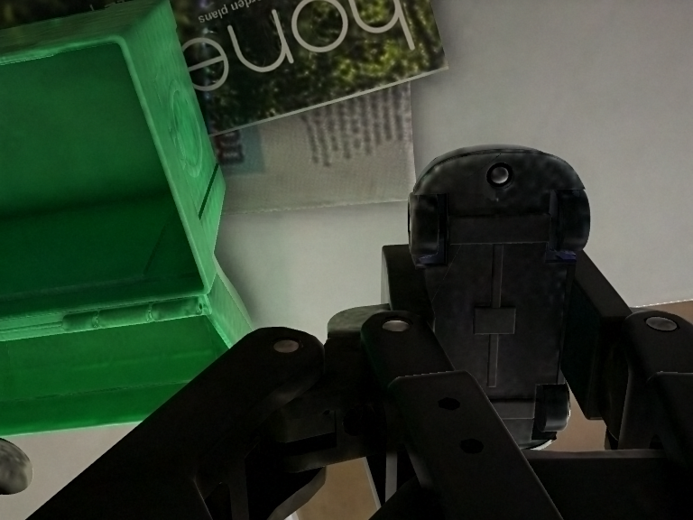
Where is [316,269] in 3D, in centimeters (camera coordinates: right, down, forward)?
(-1.1, 0.4, 28.0)

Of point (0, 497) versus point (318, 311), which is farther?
point (0, 497)

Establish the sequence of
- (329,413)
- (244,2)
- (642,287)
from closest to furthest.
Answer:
(329,413), (244,2), (642,287)

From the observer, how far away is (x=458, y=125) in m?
0.253

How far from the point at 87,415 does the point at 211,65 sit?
146 millimetres

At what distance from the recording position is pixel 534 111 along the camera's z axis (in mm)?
248

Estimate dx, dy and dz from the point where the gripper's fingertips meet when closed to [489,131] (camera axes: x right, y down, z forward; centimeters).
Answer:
(1.8, -4.9, 8.3)

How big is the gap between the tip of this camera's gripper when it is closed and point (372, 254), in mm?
108

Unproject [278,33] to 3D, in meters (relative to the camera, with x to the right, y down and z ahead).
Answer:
(-0.021, -0.071, 0.234)

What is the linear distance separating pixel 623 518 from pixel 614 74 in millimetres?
189

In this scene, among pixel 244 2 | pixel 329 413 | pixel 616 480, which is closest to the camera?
pixel 616 480

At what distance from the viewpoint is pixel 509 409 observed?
15.9 cm

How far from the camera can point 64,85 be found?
0.790 ft

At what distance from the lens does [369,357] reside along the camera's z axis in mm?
117

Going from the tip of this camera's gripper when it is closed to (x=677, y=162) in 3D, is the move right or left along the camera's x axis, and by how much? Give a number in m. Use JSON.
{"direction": "right", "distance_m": 0.081}

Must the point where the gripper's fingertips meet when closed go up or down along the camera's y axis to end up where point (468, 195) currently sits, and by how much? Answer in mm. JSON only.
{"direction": "up", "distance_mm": 18}

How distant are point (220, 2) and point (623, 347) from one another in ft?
0.555

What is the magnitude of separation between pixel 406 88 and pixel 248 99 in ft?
0.170

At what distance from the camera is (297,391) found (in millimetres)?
112

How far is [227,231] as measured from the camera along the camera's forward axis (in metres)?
0.277

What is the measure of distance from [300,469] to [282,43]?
0.154m

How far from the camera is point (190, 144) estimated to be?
0.226 m

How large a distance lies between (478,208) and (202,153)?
122 mm

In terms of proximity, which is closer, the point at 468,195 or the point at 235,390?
the point at 235,390

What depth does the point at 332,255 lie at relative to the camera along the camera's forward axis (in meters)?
0.277

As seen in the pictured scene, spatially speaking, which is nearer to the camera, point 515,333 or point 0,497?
point 515,333

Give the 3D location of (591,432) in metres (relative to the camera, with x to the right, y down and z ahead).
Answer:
(0.336, 0.237, 1.020)
